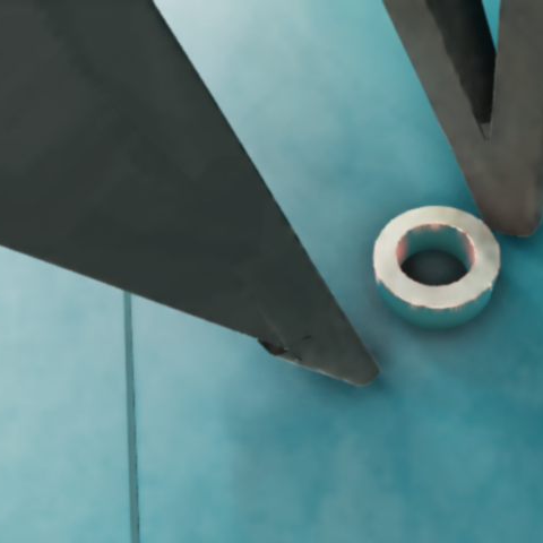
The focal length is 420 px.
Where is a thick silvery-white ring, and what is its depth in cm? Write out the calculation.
Position in the image: (479, 286)
Endpoints: (374, 267), (500, 267)
Apparent span = 500 - 374 = 126 px
Real span: about 2.4 cm
Distance from the camera = focal length * real span / apparent span = 420 * 2.4 / 126 = 8.0 cm
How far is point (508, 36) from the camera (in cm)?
6.7
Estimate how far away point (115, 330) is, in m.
0.10
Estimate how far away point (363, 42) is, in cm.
14.7
